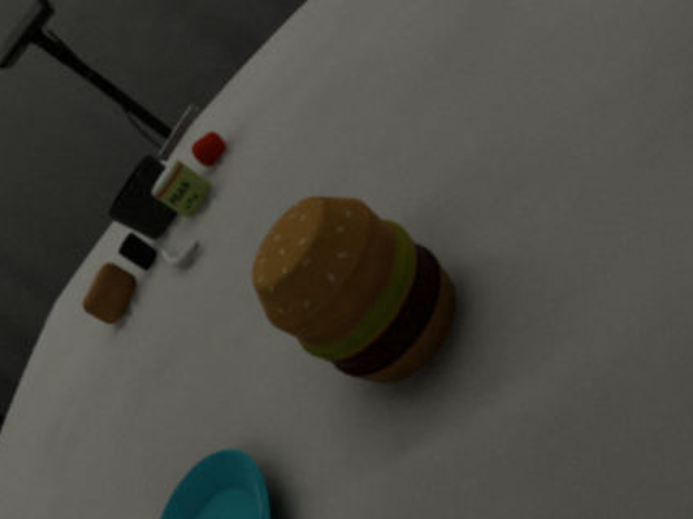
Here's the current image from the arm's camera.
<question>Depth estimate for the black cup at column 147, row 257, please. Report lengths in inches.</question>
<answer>22.3 inches</answer>
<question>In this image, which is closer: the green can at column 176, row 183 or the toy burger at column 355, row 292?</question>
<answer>the toy burger</answer>
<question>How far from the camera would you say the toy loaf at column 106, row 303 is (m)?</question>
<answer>0.533 metres</answer>
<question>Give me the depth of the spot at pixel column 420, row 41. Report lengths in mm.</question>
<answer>341 millimetres</answer>
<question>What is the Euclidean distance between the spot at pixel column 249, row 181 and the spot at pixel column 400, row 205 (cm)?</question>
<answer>23.9 centimetres</answer>
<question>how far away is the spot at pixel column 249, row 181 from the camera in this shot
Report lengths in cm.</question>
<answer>45.2 centimetres</answer>
